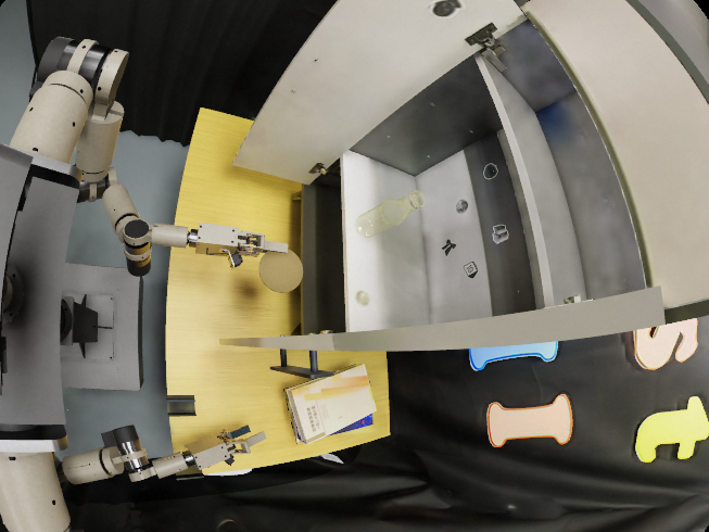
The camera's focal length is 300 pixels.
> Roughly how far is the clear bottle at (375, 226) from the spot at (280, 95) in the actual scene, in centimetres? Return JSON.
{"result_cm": 35.2}
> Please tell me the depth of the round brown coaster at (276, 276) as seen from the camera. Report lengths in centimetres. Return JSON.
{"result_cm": 62.3}
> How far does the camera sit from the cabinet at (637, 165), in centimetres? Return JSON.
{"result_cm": 21.4}
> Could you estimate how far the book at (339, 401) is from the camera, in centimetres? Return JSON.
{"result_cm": 80.9}
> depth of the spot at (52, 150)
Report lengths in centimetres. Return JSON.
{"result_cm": 25.1}
